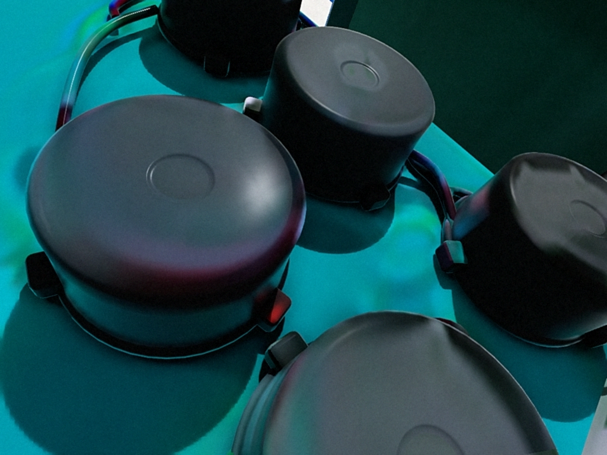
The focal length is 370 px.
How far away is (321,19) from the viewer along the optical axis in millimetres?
1794

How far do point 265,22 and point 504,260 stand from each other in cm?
14.9

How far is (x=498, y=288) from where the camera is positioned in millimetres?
141

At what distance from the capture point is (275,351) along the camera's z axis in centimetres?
10.9

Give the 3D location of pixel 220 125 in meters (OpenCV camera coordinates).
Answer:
(-0.026, -0.032, 0.113)

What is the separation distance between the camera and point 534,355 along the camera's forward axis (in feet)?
0.48

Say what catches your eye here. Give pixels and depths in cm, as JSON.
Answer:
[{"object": "black cylinder", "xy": [336, 97], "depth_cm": 13.7}]

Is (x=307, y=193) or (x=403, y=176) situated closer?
(x=307, y=193)

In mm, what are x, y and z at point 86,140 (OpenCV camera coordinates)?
(-57, -23, 97)

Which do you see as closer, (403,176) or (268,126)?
(268,126)

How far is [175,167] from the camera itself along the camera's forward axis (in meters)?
0.10

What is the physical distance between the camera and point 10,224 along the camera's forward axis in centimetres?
11.8

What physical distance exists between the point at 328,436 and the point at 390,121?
0.11 meters

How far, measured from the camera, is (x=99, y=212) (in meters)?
0.09

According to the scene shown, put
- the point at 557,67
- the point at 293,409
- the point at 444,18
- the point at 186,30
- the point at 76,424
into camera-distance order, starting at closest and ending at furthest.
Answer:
the point at 293,409 → the point at 76,424 → the point at 186,30 → the point at 557,67 → the point at 444,18

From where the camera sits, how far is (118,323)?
3.70 inches

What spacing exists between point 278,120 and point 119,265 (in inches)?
3.49

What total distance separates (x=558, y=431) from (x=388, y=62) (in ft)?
0.52
